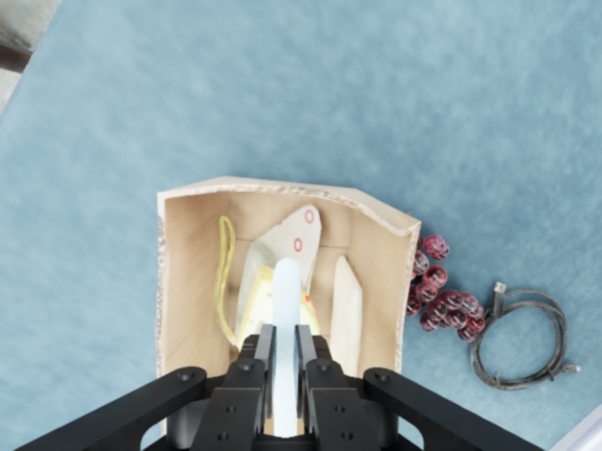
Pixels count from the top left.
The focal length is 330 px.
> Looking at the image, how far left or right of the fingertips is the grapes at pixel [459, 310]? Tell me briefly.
Estimate: 17.0 centimetres right.
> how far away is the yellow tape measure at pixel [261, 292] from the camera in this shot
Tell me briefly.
About 26.7 centimetres.
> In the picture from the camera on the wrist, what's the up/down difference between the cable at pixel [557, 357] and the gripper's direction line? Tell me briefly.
11.2 centimetres down in the tool frame.
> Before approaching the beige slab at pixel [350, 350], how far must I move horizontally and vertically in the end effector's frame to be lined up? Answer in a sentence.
Shift 5.1 centimetres right and 5.1 centimetres down.
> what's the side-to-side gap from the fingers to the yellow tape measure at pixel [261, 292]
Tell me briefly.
2.0 centimetres left, more or less.
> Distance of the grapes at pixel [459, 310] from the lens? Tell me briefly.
31.9 centimetres or so.
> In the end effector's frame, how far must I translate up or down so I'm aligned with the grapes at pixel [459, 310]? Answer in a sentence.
Go 3.9 centimetres down.
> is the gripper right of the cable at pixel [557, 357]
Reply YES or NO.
NO
